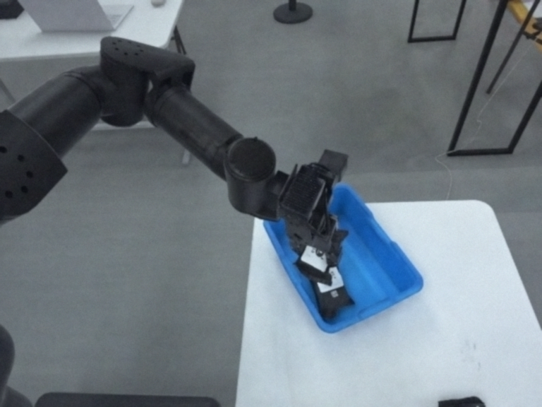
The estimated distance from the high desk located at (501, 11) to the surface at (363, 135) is 0.91 m.
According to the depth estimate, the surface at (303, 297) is 0.80 m from the camera.
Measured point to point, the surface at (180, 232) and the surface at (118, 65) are 1.45 m apart.
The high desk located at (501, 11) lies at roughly 1.53 m from the camera.
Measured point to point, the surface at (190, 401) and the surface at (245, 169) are 0.98 m apart.
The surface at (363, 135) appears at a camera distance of 2.30 m.
